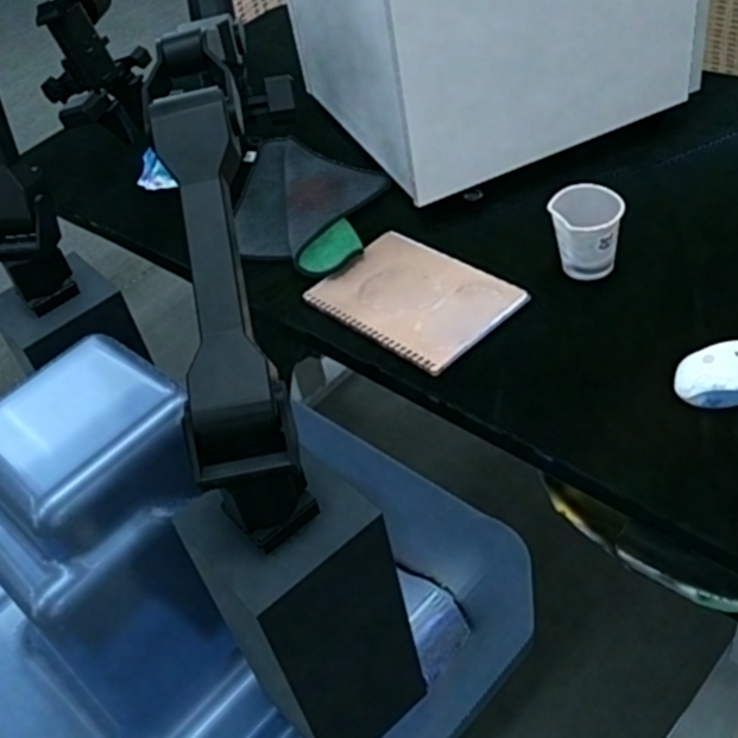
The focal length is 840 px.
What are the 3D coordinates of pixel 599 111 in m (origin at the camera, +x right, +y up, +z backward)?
(0.275, 0.310, -1.018)

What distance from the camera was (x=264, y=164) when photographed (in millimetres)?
1195

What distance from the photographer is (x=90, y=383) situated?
2.873ft

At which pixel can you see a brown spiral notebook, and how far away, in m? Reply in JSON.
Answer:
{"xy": [398, 283], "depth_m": 0.946}

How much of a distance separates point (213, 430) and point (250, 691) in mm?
492

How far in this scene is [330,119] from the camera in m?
1.269

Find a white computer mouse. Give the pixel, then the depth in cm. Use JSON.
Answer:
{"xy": [726, 378], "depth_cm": 74.7}

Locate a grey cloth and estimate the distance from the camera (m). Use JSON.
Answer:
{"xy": [282, 184], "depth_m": 1.146}

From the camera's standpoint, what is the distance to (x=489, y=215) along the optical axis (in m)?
1.024

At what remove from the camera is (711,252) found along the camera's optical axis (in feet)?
2.989

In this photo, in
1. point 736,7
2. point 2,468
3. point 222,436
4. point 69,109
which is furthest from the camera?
point 736,7

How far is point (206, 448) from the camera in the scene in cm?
67.4

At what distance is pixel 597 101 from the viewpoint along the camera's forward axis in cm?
100.8

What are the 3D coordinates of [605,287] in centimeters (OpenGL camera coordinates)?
(24.7, 8.7, -89.9)

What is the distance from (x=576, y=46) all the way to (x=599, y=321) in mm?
325

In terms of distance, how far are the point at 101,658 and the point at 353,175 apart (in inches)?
26.43

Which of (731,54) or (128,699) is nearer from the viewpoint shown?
(128,699)

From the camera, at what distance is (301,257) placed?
1007 millimetres

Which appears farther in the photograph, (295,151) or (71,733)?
(295,151)

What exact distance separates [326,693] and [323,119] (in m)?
0.830
